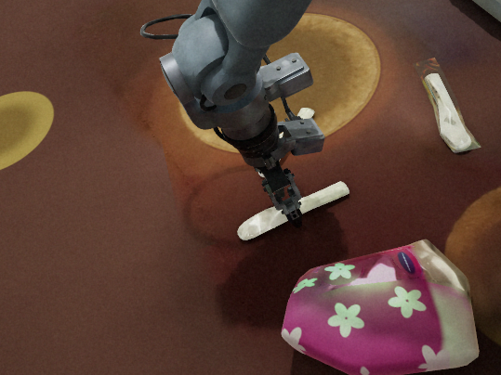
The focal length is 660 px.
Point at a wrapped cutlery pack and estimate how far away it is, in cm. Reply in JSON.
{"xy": [443, 100], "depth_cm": 99.3}
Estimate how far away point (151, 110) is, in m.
1.186
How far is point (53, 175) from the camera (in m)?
1.137
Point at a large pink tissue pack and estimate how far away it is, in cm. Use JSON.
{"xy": [360, 330], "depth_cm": 71.4}
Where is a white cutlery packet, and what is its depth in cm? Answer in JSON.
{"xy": [262, 222], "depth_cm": 92.6}
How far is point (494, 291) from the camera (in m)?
0.788
